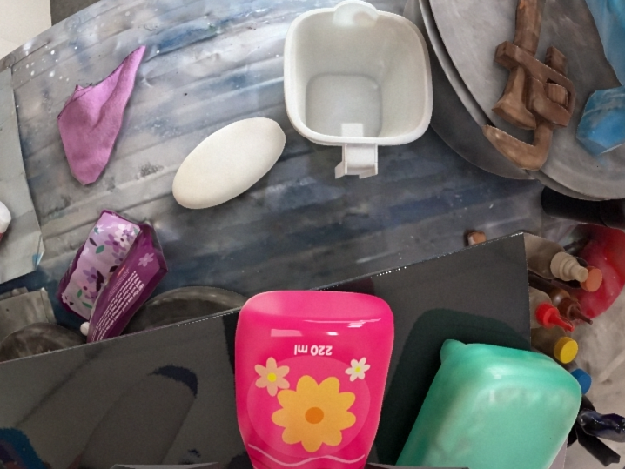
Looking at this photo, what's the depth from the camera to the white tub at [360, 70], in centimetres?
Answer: 33.2cm.
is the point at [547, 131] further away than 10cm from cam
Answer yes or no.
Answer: Yes.
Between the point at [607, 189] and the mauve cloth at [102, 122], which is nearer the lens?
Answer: That would be the point at [607, 189].
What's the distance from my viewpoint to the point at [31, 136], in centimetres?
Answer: That's 43.0cm.
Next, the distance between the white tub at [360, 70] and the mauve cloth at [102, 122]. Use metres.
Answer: It's about 0.313m.
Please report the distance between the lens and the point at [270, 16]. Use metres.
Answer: Approximately 0.424m.
